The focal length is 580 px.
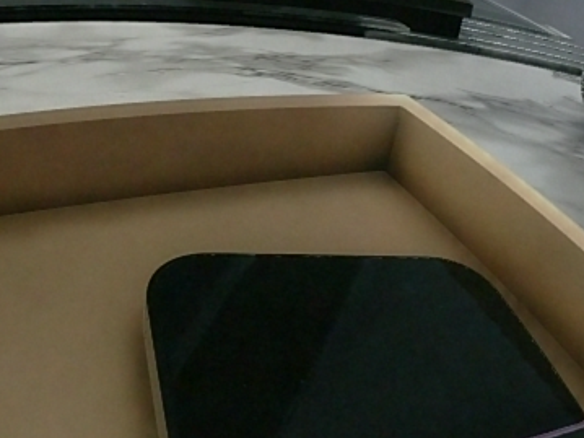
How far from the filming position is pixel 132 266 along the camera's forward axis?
11.0 centimetres

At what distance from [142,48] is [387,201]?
149mm

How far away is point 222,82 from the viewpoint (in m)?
0.22

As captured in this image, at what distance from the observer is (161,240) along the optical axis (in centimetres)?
11.8

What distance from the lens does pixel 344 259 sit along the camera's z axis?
109mm

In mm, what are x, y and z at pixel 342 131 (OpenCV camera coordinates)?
(13, -22, 148)

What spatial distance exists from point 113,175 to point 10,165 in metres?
0.02

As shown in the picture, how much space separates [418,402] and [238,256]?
4.0 cm

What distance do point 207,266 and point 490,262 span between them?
0.228 ft

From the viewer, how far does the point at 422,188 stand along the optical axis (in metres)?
0.15

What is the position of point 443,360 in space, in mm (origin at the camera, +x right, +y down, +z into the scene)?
(25, 23, 91)

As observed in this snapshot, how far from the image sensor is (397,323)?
0.317 ft

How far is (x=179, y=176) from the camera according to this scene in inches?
5.22

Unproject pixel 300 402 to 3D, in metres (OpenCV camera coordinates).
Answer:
(0.002, 0.025, 0.076)

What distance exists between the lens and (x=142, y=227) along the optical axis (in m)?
0.12

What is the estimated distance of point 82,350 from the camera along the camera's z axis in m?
0.09
